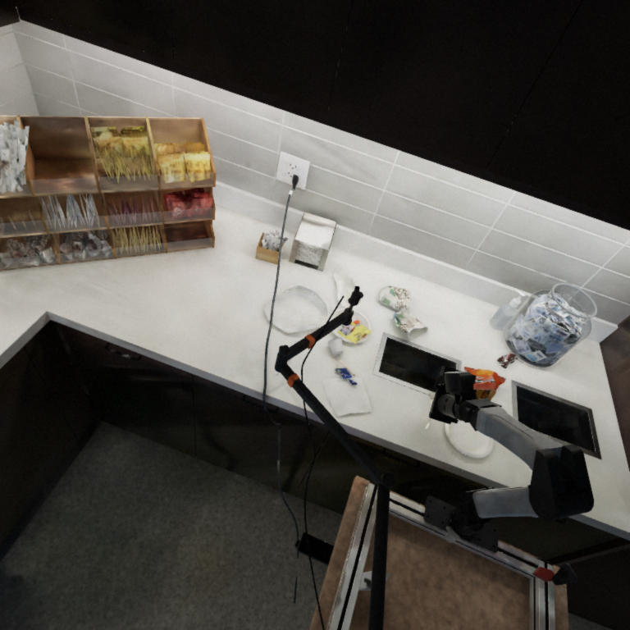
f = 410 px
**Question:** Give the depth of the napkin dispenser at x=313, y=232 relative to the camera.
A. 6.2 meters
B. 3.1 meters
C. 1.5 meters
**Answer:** C

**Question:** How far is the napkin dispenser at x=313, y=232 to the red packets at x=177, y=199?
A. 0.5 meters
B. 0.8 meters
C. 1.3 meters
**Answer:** A

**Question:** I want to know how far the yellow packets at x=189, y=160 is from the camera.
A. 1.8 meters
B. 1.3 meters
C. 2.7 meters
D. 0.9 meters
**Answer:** B

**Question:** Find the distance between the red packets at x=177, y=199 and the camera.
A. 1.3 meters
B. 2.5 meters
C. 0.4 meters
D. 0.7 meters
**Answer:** A

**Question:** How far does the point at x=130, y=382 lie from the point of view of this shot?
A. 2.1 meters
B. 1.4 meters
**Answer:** B

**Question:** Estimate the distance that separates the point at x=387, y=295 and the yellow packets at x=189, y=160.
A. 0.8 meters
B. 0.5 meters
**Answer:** A

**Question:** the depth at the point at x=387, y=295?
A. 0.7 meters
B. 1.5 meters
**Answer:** B

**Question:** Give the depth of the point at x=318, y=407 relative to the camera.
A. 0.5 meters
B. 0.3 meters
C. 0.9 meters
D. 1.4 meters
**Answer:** C

